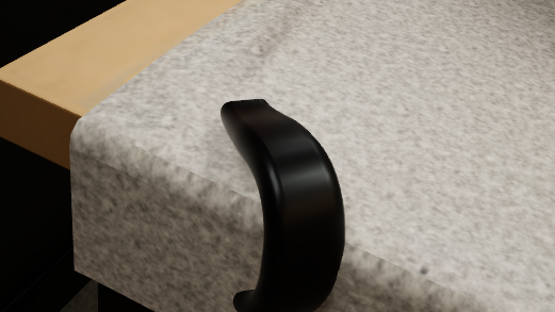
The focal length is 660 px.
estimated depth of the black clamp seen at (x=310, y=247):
18 cm
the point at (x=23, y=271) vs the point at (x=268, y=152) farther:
the point at (x=23, y=271)
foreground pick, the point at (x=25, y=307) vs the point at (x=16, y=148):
the point at (x=16, y=148)
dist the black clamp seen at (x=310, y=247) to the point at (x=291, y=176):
2 cm
